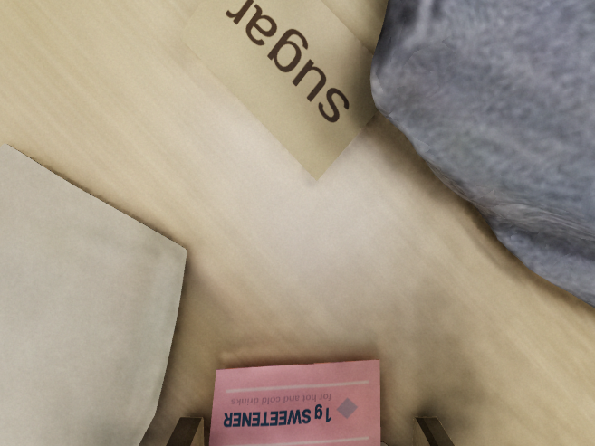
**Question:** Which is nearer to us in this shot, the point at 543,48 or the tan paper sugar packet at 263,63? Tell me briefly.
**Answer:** The point at 543,48 is closest.

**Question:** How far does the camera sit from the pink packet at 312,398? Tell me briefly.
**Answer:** Approximately 123 millimetres.

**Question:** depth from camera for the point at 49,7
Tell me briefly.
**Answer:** I'd say 113 millimetres.

